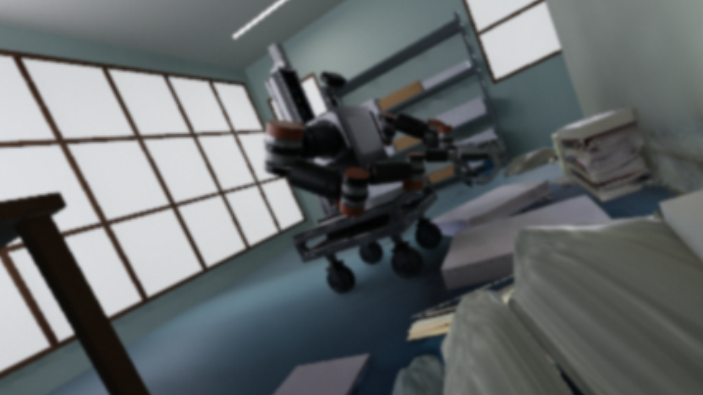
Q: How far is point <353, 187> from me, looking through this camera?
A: Around 1.073 meters.
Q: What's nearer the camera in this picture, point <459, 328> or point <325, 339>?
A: Point <459, 328>.
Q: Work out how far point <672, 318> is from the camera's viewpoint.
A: Around 0.360 meters.
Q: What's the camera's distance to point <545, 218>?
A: Around 1.113 meters.
